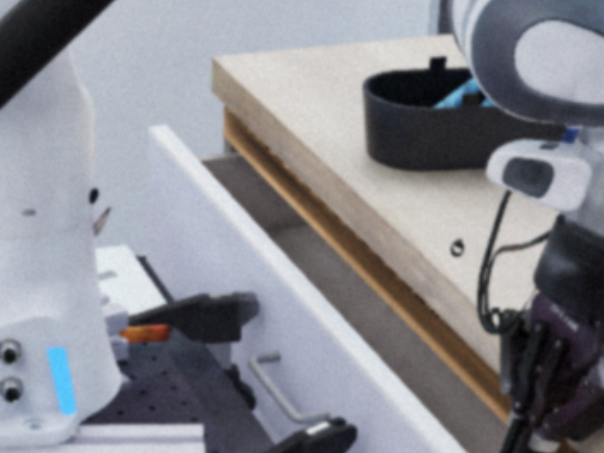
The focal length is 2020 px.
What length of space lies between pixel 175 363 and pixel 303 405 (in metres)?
0.12

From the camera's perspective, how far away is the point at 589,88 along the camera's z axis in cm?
121.1

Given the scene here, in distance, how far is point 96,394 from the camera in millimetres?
1434

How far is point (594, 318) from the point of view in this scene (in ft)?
4.18

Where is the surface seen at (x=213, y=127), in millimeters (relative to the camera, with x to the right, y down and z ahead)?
(-144, -160, 3262)

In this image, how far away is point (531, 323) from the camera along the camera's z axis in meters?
1.34

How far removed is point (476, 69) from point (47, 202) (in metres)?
0.32

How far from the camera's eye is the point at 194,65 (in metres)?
3.20

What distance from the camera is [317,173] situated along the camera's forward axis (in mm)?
1704

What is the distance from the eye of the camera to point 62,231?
137.9cm

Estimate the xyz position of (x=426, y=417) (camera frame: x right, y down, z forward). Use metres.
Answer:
(0.087, 0.133, 1.407)

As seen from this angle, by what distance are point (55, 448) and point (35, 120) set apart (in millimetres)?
234

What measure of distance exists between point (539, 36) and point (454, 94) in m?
0.50

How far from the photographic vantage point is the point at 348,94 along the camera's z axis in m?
1.83

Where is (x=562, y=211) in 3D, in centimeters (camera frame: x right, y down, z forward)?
(16.2, -0.9, 126.7)

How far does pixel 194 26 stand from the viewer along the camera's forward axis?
3176mm
